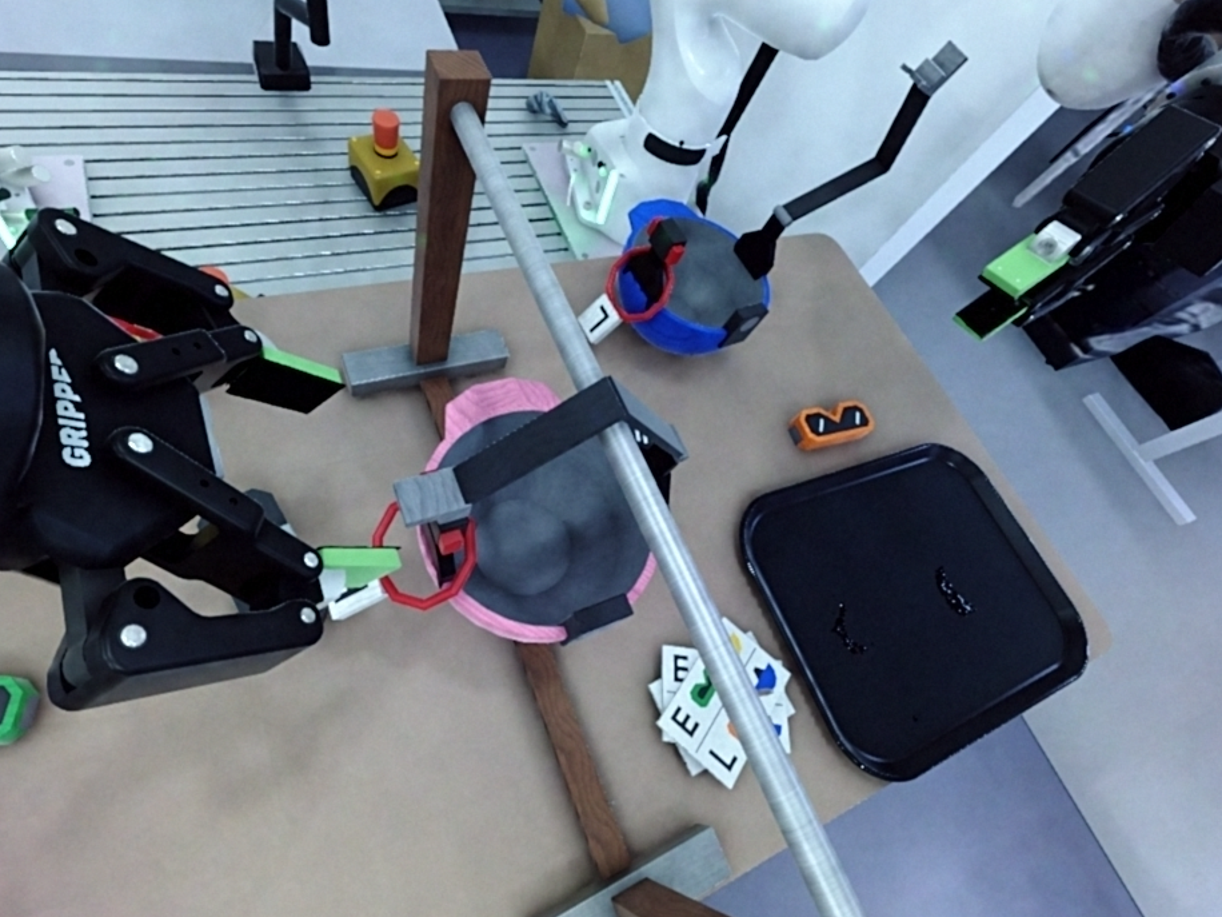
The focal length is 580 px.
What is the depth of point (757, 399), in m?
0.643
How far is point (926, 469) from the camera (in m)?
0.656
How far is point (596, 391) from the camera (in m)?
0.252
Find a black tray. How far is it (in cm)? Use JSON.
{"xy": [887, 664], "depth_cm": 53.9}
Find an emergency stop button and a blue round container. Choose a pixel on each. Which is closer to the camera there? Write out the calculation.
Emergency stop button: at (378, 151), depth ≈ 74.6 cm
Blue round container: at (726, 292), depth ≈ 65.1 cm
Comparison: 65.1 < 74.6
Closer: blue round container
